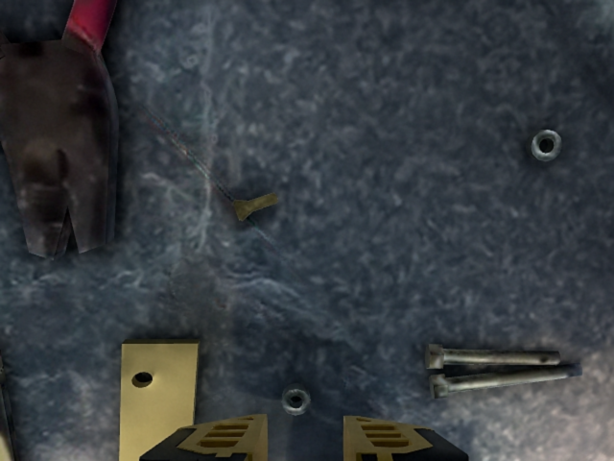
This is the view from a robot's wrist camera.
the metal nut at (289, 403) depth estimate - 20 cm
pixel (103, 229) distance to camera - 18 cm
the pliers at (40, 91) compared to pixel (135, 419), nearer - the pliers at (40, 91)
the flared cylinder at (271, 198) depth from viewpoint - 19 cm
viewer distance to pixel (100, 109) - 17 cm
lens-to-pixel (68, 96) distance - 17 cm
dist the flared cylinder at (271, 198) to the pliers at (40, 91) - 8 cm
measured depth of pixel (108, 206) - 18 cm
